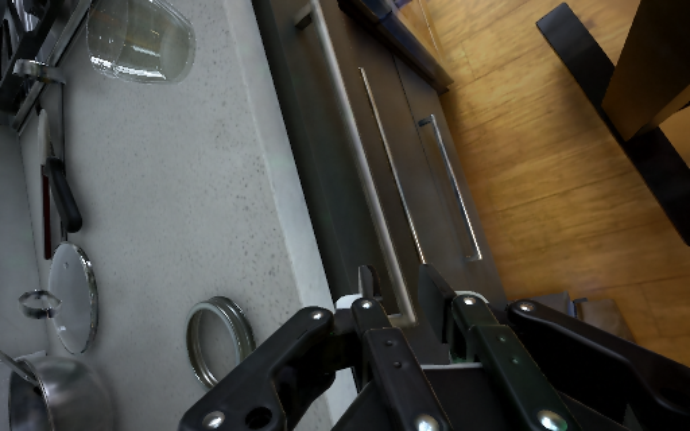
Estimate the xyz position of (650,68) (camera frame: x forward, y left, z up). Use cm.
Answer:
(41.2, -38.2, 18.5)

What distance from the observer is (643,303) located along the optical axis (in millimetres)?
823

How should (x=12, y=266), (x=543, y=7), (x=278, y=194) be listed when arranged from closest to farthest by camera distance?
(x=278, y=194) < (x=12, y=266) < (x=543, y=7)

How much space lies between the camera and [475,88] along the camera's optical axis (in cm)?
102.3

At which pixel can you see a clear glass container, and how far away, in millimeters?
(147, 54), 280 millimeters

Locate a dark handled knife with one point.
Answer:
(46, 152)

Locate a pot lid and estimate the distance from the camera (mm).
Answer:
[69,301], 470 mm

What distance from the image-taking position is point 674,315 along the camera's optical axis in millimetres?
792

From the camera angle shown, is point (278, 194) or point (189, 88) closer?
point (278, 194)

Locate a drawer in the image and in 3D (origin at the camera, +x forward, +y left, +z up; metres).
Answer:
(472, 237), at (0.698, -0.270, -0.047)

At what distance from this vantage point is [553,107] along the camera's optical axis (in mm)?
913

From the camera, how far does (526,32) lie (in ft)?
3.090

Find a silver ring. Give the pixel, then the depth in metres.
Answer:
(192,352), 0.325 metres

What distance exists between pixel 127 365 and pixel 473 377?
19.13 inches

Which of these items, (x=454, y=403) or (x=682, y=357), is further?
(x=682, y=357)

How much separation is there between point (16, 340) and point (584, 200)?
1270mm

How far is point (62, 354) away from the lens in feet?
1.833

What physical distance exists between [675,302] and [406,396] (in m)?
1.072

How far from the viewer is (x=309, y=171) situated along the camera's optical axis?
0.304 meters

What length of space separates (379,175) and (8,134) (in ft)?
2.442

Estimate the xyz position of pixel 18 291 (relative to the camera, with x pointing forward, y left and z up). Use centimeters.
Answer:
(58.5, 58.0, -13.5)

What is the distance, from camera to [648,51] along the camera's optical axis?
0.392 m
